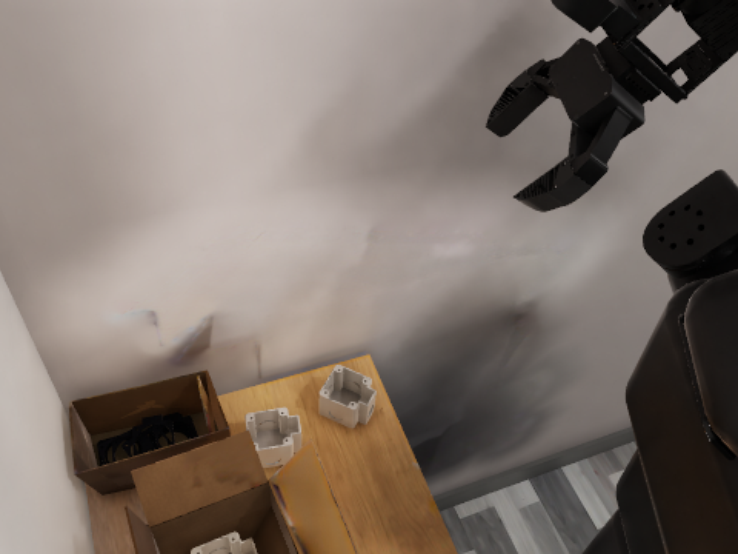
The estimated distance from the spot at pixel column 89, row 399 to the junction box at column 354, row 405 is 33.2 centimeters.
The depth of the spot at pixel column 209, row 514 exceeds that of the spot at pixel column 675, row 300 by 12.5 centimeters.
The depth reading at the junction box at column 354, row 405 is 97.5 centimeters.
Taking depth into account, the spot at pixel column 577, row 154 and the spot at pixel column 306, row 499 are 45.6 centimeters apart.
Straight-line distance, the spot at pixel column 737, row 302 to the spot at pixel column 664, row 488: 26.1 centimeters.
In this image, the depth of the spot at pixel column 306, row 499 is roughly 78.2 centimeters.
